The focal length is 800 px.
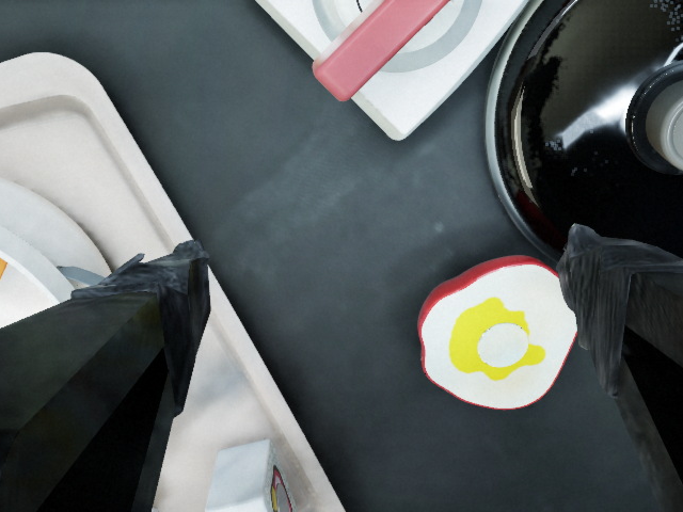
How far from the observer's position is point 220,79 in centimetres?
25.5

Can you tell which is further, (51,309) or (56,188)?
(56,188)

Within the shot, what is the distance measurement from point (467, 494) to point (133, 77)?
204mm

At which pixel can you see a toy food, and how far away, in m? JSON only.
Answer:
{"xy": [486, 362], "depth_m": 0.268}

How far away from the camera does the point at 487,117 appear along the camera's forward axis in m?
0.25

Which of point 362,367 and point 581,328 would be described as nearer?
point 581,328

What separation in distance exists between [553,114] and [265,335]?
12.7 cm

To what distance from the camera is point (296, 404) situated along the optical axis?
1.000 feet

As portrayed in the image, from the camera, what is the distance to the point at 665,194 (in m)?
0.26

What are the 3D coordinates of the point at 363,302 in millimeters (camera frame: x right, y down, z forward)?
(8, 17, 288)

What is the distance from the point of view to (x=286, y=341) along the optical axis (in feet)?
0.96

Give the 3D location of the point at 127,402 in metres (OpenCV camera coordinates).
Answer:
(-0.033, 0.022, 0.123)

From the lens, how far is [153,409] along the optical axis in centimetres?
12.2

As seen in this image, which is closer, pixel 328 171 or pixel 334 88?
pixel 334 88

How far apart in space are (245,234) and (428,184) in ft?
0.21

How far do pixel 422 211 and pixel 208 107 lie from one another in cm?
7.9

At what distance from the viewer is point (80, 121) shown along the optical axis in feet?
0.84

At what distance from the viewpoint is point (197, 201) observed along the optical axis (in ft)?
0.89
